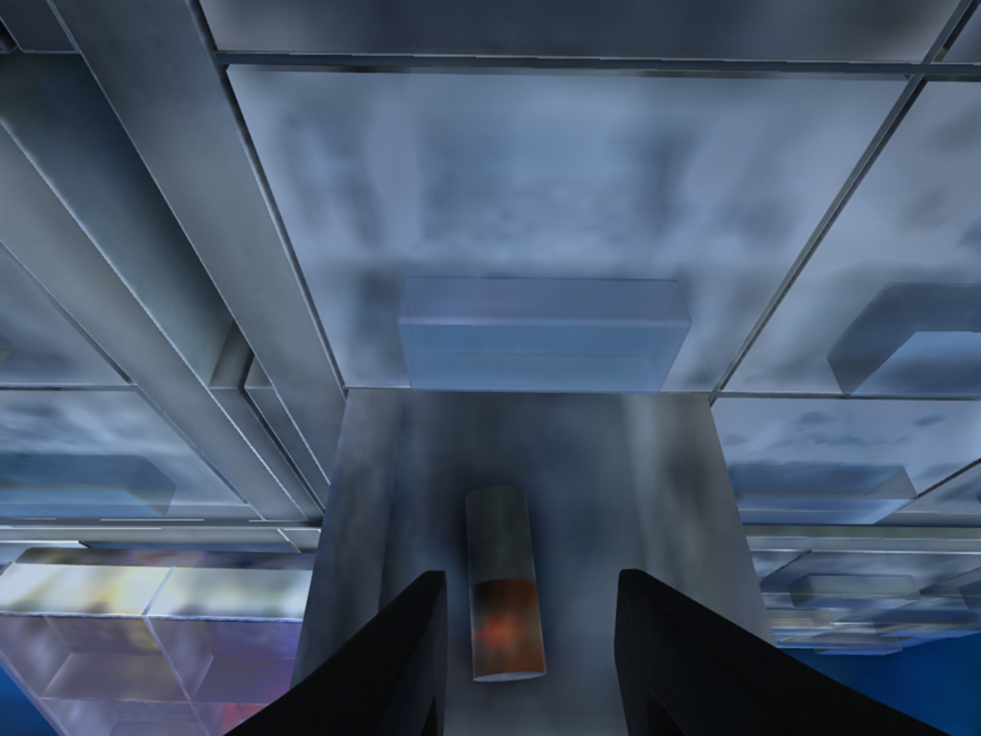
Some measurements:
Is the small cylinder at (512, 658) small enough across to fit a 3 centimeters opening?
yes
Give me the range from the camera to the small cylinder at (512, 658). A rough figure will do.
10 centimeters
